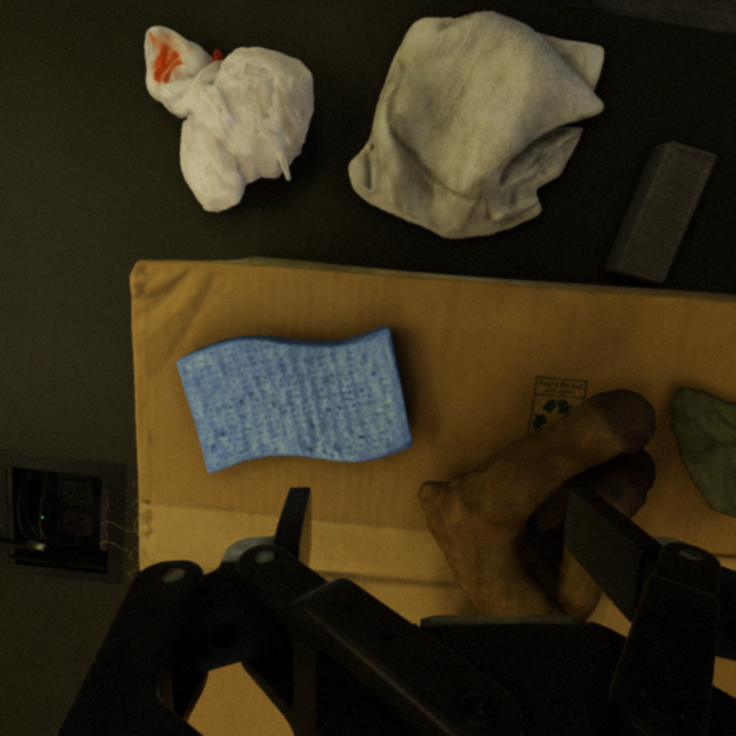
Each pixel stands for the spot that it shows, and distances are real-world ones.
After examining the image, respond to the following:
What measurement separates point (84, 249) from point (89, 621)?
1.510 ft

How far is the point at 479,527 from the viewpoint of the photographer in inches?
8.87

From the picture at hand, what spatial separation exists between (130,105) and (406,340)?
409 mm

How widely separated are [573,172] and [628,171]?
5.6 centimetres

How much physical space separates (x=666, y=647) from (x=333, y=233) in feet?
1.510

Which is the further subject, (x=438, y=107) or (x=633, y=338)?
(x=438, y=107)

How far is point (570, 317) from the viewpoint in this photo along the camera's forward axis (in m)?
0.249

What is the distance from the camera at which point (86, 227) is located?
48.7 centimetres

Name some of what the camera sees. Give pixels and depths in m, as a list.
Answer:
- grey block (670, 206): 0.458 m
- white crumpled cloth (481, 178): 0.438 m
- blue block (308, 410): 0.237 m
- white plush toy (257, 100): 0.396 m

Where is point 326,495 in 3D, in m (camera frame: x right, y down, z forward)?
(-0.024, 0.074, 0.270)

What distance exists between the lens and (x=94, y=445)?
54.1 centimetres

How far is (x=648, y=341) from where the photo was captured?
25.2cm

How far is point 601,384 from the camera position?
0.257 meters

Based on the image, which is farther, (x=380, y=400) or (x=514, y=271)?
(x=514, y=271)

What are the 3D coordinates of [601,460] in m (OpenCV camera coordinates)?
(0.107, 0.042, 0.215)

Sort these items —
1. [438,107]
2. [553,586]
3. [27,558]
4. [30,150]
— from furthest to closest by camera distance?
1. [27,558]
2. [30,150]
3. [438,107]
4. [553,586]

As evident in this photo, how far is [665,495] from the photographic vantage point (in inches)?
10.71

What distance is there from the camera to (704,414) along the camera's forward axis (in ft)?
0.814
